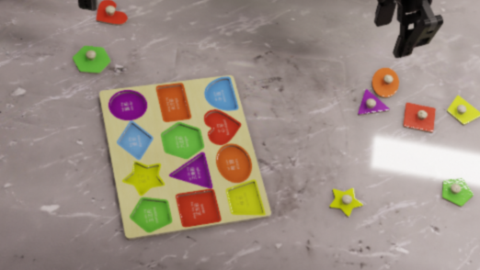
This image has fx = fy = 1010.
estimated width of the puzzle board:
0.2 meters
the puzzle board distance from lens:
1.3 meters
